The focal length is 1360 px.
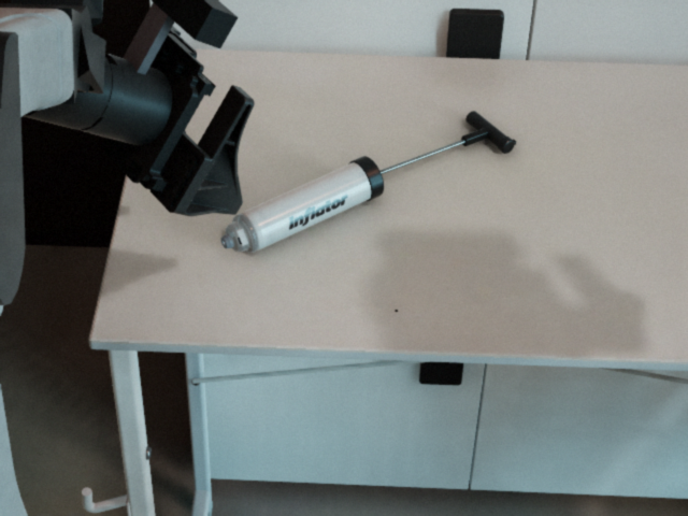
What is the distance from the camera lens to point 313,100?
4.222 ft

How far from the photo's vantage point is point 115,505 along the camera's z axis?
1.245 meters

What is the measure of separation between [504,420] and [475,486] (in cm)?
14.8

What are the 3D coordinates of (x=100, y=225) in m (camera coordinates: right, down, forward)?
(-0.394, -0.053, 2.198)

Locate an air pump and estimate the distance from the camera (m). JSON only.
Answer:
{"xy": [255, 233], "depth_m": 1.116}

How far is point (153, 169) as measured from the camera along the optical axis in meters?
0.973

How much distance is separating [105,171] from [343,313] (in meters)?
1.104

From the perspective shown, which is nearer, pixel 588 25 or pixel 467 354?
pixel 467 354

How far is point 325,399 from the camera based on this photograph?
69.00 inches

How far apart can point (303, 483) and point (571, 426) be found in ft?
1.277

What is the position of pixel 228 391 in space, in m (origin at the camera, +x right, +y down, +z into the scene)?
(-0.149, 0.172, 1.750)

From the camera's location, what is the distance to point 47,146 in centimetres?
208.5

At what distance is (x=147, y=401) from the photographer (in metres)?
2.005

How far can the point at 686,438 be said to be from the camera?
1778 millimetres

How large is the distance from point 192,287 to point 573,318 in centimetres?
30.9

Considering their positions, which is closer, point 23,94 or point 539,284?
point 23,94

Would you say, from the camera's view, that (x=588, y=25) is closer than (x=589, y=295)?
No

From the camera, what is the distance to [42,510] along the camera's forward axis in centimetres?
186.6
